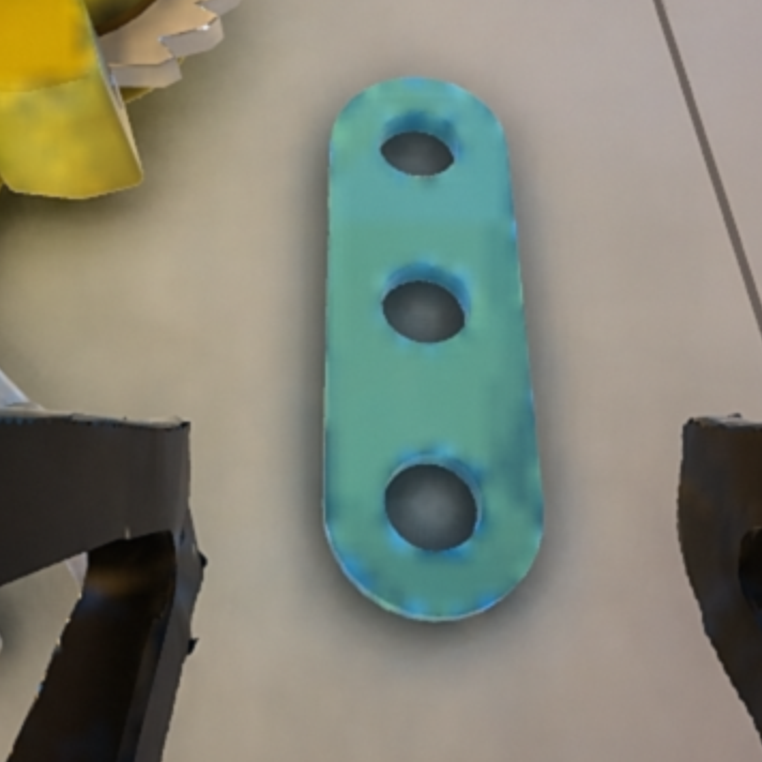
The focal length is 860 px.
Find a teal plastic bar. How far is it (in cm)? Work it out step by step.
Position in the image: (369, 369)
Opposite edges: (325, 348), (526, 348)
Size in the image = 526 − 325 = 201 px
Physical size ≈ 3.4 cm
Depth = focal length × physical size / size in the image = 860 × 3.4 / 201 = 14.5 cm
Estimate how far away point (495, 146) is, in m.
0.17
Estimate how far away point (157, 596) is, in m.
0.07
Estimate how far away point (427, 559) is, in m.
0.13
